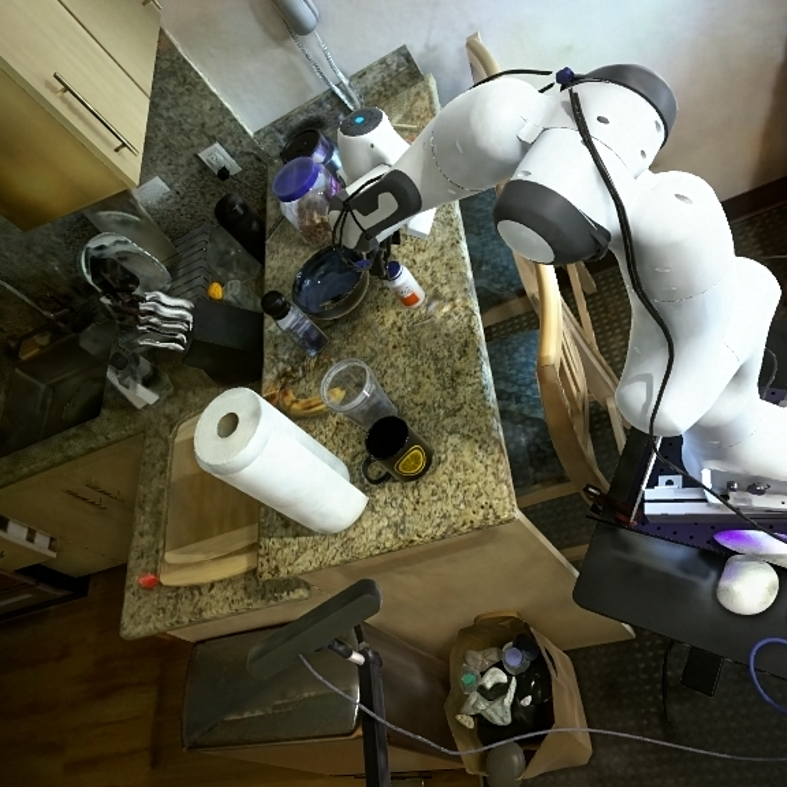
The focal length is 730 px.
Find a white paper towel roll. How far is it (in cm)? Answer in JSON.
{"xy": [282, 467], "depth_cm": 114.9}
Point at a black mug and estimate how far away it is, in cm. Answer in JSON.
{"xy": [402, 457], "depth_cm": 120.9}
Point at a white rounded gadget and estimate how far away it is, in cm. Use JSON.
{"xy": [746, 580], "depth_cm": 109.9}
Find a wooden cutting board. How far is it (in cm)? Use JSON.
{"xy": [186, 574], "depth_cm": 159.5}
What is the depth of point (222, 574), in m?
1.540
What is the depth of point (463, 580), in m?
1.468
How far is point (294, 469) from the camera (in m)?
1.165
